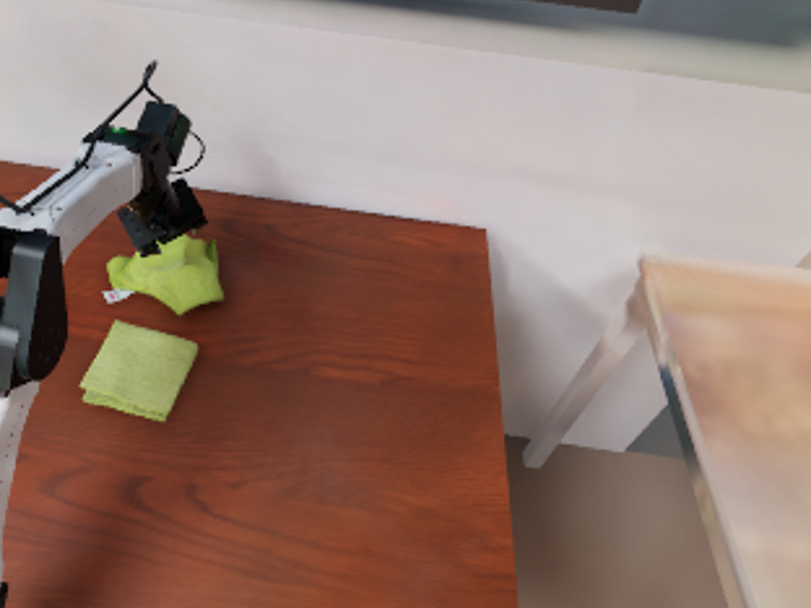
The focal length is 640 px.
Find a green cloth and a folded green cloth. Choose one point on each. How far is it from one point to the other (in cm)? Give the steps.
Green cloth: at (183, 279), depth ≈ 94.6 cm
Folded green cloth: at (123, 362), depth ≈ 89.5 cm
Difference across the image ≈ 13.3 cm
Depth difference = 94.6 - 89.5 = 5.1 cm
Straight-line distance = √(difference across the image² + depth difference²) = √(13.3² + 5.1²) = 14.2 cm
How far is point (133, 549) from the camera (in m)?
0.750
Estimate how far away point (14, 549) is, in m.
0.741
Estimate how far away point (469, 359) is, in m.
0.965
